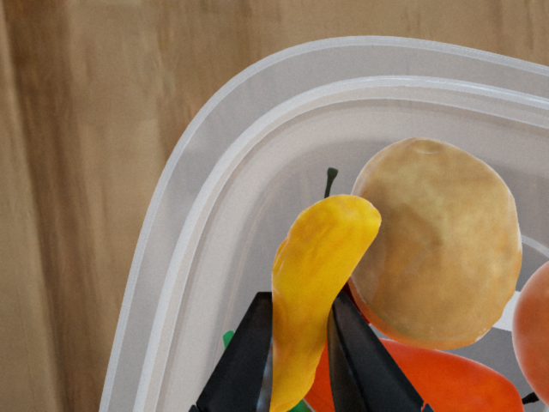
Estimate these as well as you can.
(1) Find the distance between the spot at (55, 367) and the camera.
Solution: ~16.5 cm
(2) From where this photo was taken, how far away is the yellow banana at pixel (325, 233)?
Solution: ~8.7 cm
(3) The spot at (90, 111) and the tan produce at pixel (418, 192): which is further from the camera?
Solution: The spot at (90, 111)
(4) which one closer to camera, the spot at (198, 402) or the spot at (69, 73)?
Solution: The spot at (198, 402)
